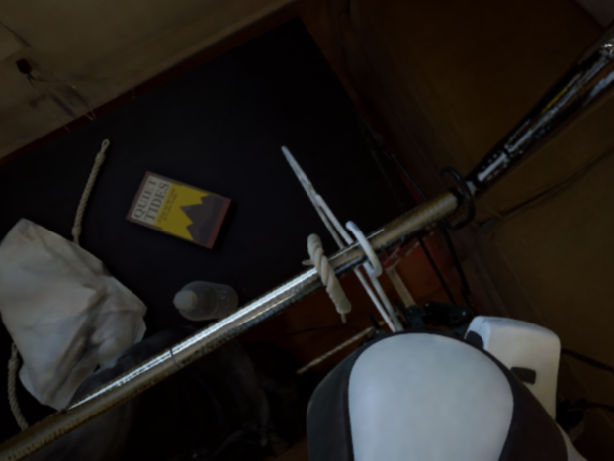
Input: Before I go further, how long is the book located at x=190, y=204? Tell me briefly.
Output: That's around 190 mm.
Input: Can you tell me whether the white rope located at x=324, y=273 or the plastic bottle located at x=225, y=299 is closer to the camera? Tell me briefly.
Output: The white rope, by the look of it.
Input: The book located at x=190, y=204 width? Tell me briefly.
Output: Maybe 105 mm.
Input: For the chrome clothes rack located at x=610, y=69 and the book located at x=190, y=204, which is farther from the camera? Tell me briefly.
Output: The book is deeper.
